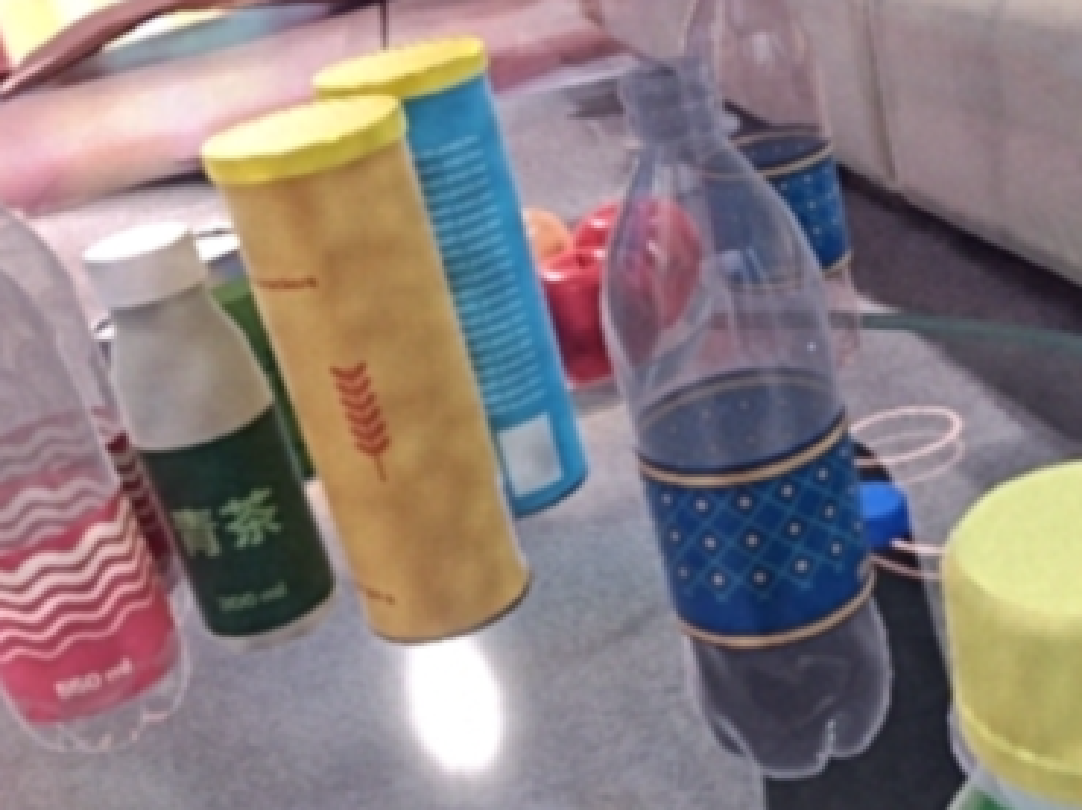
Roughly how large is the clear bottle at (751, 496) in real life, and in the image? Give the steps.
Actual span: about 21.8 cm
Edges: (664, 58), (807, 774)
Apparent span = sqrt((807 - 664)^2 + (774 - 58)^2) = 730 px
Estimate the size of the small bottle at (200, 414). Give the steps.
Actual span: about 17.2 cm
Edges: (135, 228), (281, 645)
Apparent span = sqrt((281 - 135)^2 + (645 - 228)^2) = 442 px
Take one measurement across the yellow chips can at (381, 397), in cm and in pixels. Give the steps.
Actual span: about 6.7 cm
Edges: (298, 421), (473, 371)
Apparent span = sqrt((473 - 298)^2 + (421 - 371)^2) = 182 px
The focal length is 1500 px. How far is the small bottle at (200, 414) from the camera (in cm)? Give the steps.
Depth = focal length * actual span / apparent span = 1500 * 17.2 / 442 = 58.4 cm
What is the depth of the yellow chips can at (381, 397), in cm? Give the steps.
Depth = focal length * actual span / apparent span = 1500 * 6.7 / 182 = 55.2 cm
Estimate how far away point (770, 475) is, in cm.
41.6
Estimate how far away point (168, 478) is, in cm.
56.6
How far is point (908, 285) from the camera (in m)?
1.843
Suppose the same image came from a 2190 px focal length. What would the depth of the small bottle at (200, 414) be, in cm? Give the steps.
Depth = focal length * actual span / apparent span = 2190 * 17.2 / 442 = 85.2 cm
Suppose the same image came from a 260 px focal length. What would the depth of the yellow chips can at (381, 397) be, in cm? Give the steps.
Depth = focal length * actual span / apparent span = 260 * 6.7 / 182 = 9.6 cm
